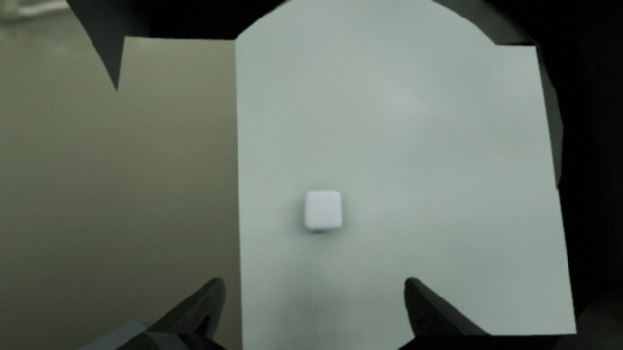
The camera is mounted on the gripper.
1. Relative to the gripper, how far over to the left or right is the white rounded cube near (319, 218) in cm? Return JSON. Count right as positive.
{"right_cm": 0.5}
2. Is point (373, 166) left or right of the robot hand? Return JSON.
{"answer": "right"}
3. Which vertical way does the arm shift, in its camera's picture, to aim straight at point (483, 64)? Return JSON.
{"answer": "up"}
